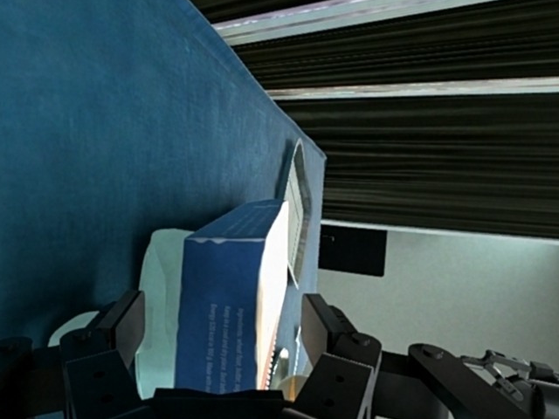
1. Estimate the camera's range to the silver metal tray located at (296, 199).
approximately 25.6 inches
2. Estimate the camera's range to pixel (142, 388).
approximately 7.7 inches
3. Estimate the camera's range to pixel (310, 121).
approximately 41.1 inches
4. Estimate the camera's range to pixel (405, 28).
approximately 21.4 inches
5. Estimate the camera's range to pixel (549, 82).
approximately 32.9 inches
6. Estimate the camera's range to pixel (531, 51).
approximately 26.5 inches
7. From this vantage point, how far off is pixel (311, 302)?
approximately 5.4 inches
